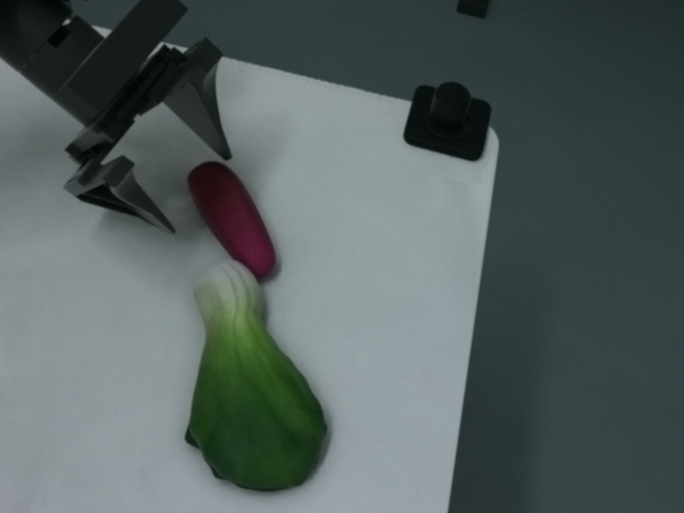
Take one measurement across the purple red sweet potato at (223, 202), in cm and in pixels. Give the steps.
Actual size ≈ 10.9 cm
Endpoints: (200, 163), (267, 275)
Size in the image = √((267 − 200)² + (275 − 163)²) = 131 px
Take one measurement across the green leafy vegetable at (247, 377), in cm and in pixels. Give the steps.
Actual size ≈ 7.6 cm
Endpoints: (190, 408), (288, 357)
Size in the image = √((288 − 190)² + (408 − 357)²) = 110 px
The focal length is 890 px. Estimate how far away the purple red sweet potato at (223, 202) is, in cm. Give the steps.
Distance from the camera = focal length × actual size ÷ size in the image = 890 × 10.9 ÷ 131 = 74.1 cm
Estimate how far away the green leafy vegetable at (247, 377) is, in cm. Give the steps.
Distance from the camera = focal length × actual size ÷ size in the image = 890 × 7.6 ÷ 110 = 61.5 cm
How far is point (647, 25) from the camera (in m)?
2.204
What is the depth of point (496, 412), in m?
1.526
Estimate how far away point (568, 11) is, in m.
2.184
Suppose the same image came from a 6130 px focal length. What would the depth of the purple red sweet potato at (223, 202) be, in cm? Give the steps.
Distance from the camera = focal length × actual size ÷ size in the image = 6130 × 10.9 ÷ 131 = 510.1 cm
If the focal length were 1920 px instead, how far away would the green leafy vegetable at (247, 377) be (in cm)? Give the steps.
Distance from the camera = focal length × actual size ÷ size in the image = 1920 × 7.6 ÷ 110 = 132.7 cm
